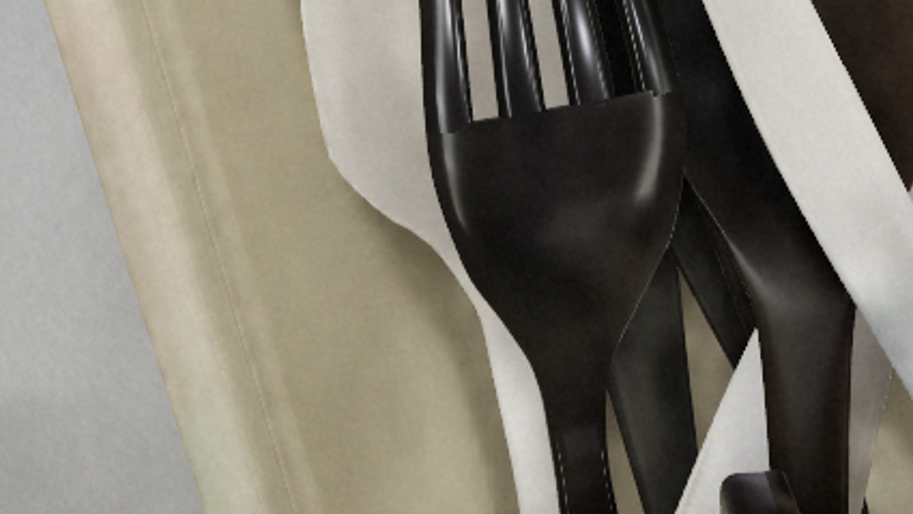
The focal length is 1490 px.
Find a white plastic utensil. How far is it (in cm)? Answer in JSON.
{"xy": [806, 130], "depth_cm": 15.4}
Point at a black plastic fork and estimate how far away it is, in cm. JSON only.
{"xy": [559, 183], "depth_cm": 15.9}
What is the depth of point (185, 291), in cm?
13.7
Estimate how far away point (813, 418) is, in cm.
16.5
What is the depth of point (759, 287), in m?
0.165
